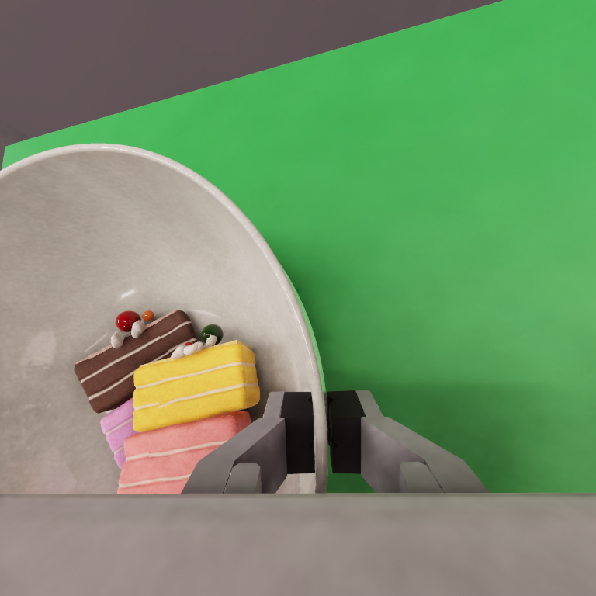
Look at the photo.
Camera-to-point at column 427, row 29 range in m? Tell me briefly.
Around 0.169 m.

Please tell me the depth of the point at column 326, row 303 as seen from the camera. I need it in m. Tell me briefly.
Looks like 0.160 m.

I want to know how far the point at column 356, row 369 is from the camera. I need it in m. Tell me briefly.
That's 0.151 m.

Which is the closer of the two, the point at column 395, row 136 or the point at column 348, row 458? Tell me briefly.
The point at column 348, row 458, it seems.

Using depth, how far is the point at column 393, row 154 from the point at column 427, row 29 in m? Tell me briefly.
0.094 m or so.

what depth is the point at column 393, row 154 at
I need it in m. Tell me briefly.
It's about 0.162 m away.

need distance the point at column 455, row 334 to the point at column 395, row 136
I need it in m. Tell me briefly.
The distance is about 0.134 m.

